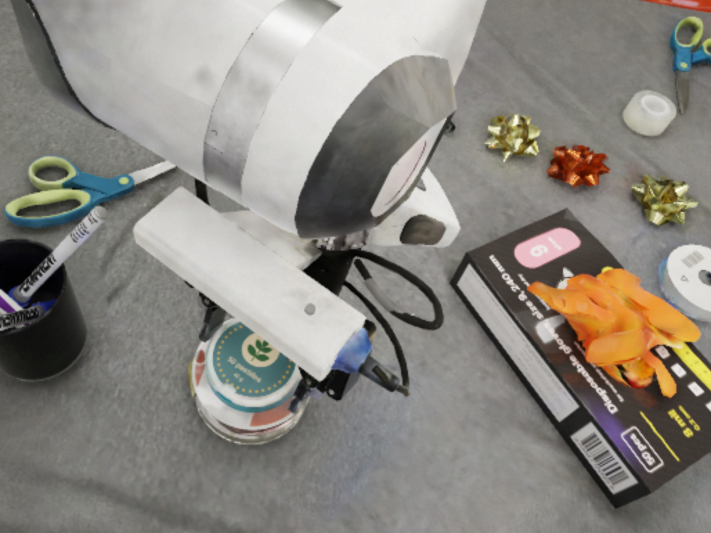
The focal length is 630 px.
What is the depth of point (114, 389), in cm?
54.4
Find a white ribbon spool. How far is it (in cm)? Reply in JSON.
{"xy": [688, 274], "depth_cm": 65.1}
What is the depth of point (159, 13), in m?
0.240
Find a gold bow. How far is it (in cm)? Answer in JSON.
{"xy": [520, 136], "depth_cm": 74.4}
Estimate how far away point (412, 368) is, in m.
0.583
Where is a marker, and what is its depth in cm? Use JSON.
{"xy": [51, 259], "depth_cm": 47.5}
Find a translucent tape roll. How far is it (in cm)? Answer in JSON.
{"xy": [645, 119], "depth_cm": 77.5}
